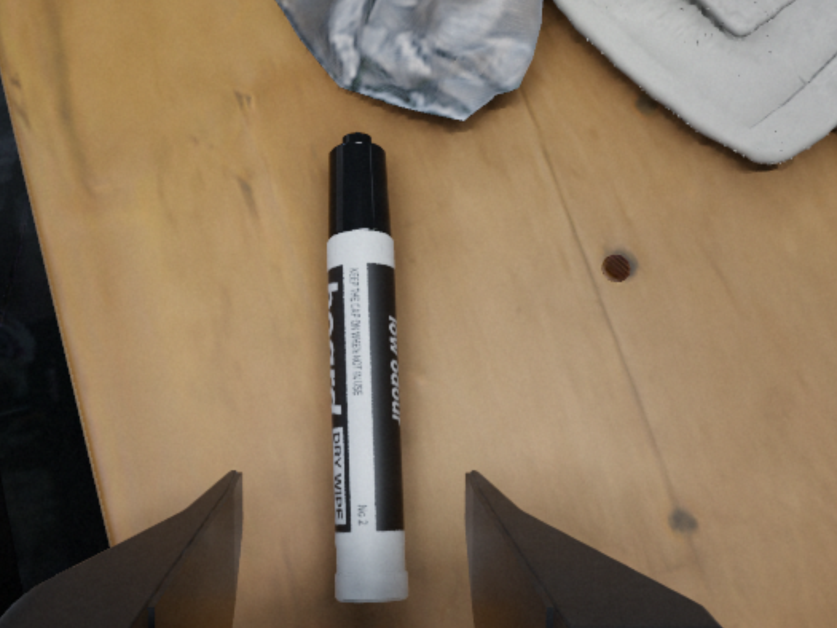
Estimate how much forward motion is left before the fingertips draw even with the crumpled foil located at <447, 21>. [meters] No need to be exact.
0.07 m
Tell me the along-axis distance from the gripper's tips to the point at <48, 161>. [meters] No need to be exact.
0.07 m
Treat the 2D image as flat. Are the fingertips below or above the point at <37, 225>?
below
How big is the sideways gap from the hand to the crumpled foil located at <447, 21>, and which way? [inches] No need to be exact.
1 in right
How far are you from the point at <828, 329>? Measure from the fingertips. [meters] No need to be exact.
0.14 m
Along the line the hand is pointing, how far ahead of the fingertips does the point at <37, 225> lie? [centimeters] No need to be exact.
7 cm
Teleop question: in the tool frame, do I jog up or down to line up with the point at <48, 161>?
up
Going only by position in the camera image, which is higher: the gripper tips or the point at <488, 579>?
the gripper tips
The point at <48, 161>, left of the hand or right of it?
left
